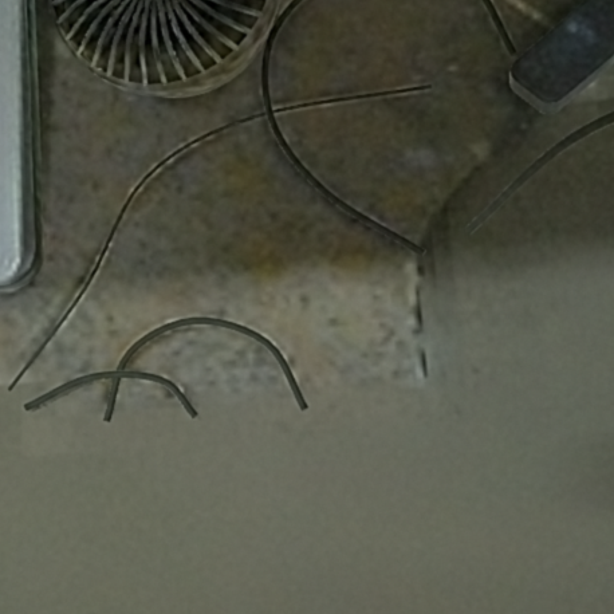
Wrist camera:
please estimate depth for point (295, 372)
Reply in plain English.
Its depth is about 86.7 centimetres.
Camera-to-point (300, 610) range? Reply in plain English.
About 83.2 centimetres.
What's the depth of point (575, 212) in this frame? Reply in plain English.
Close to 85.4 centimetres.
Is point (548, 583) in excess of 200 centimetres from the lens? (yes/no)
no
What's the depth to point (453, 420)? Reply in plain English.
I'd estimate 84.0 centimetres.
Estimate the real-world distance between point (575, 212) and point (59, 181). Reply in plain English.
45.3 centimetres
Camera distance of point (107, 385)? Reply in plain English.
Somewhere near 89.2 centimetres.
